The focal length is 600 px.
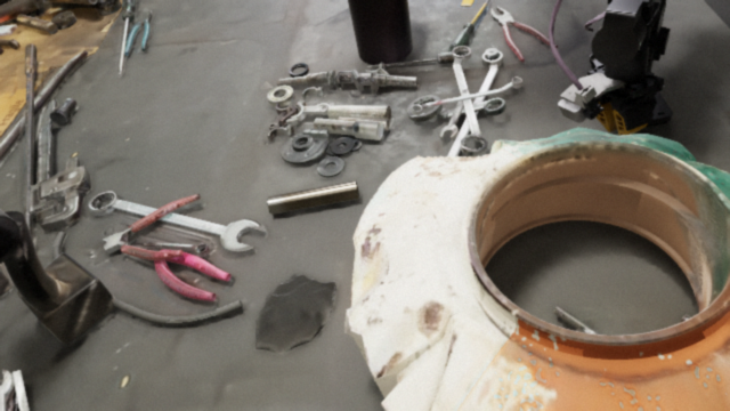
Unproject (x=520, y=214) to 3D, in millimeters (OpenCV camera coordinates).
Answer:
(206, 11, 797)

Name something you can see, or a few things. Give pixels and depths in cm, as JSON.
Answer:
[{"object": "dark grey rag", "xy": [276, 332], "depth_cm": 82.7}, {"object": "red pliers", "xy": [122, 244], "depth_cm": 98.1}, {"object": "pipe wrench", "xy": [46, 187], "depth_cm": 110.7}]

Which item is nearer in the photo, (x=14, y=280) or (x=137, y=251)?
(x=14, y=280)

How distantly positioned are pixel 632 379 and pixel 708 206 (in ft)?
0.781

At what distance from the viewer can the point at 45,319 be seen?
0.844 meters

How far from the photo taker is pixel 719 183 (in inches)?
27.10

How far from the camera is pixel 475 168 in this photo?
779 mm

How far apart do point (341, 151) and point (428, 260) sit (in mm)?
412

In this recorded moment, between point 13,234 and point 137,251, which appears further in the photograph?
point 137,251

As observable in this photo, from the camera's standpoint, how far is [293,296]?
0.857m

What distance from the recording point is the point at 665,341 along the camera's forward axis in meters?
0.556

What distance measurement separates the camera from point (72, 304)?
861 millimetres

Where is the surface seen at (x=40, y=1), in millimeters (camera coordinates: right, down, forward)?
(-901, -565, 1672)

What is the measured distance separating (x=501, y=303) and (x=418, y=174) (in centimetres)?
24.7

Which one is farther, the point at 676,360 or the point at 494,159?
the point at 494,159

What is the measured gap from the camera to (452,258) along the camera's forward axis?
0.683 m

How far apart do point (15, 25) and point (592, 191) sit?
5.229ft

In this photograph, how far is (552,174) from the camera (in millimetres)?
771
